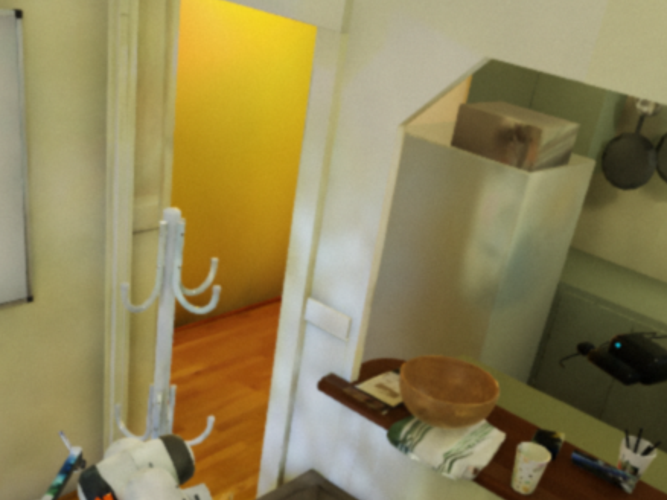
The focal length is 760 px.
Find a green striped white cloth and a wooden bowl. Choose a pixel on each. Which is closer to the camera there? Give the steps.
Green striped white cloth: at (440, 456), depth: about 201.8 cm
Wooden bowl: at (425, 378), depth: about 223.4 cm
Depths: 201.8 < 223.4
Closer: green striped white cloth
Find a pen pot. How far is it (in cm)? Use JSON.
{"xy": [638, 465], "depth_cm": 202.3}
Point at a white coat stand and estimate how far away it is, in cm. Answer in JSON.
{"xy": [175, 241], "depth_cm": 176.0}
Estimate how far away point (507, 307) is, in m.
3.480
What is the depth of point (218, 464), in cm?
351.7
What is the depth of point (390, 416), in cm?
214.5
